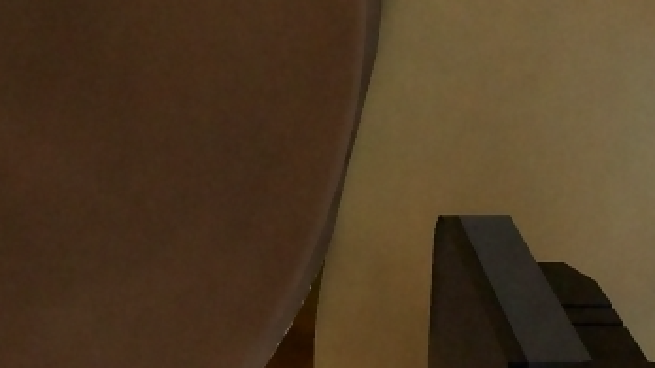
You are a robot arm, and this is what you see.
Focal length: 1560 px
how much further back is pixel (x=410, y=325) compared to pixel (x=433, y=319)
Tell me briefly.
Approximately 5.3 cm.
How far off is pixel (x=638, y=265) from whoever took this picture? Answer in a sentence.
Its depth is about 18.9 cm.
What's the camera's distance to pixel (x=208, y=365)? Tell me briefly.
Estimated at 23.4 cm.
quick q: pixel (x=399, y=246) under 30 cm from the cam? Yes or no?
yes
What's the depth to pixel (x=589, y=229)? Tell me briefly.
Roughly 19.0 cm from the viewpoint.
